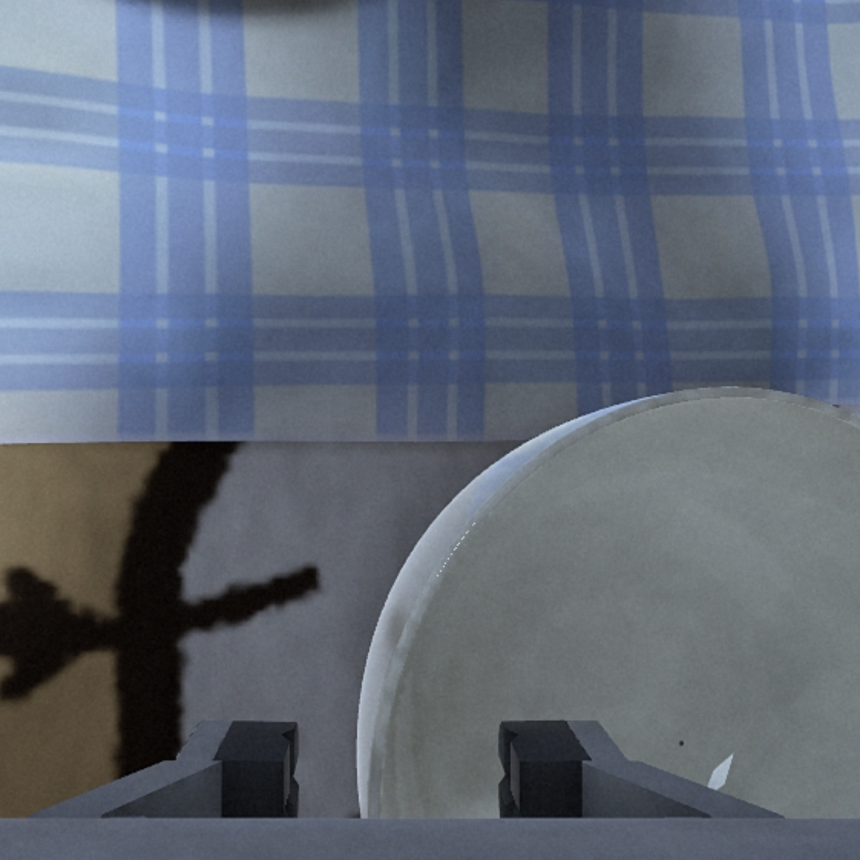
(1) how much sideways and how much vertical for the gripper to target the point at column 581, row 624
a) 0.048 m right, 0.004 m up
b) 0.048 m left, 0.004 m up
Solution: a) 0.048 m right, 0.004 m up
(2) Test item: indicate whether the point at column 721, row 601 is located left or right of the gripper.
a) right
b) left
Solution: a) right
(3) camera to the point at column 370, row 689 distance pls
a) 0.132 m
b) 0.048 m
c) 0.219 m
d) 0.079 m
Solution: a) 0.132 m
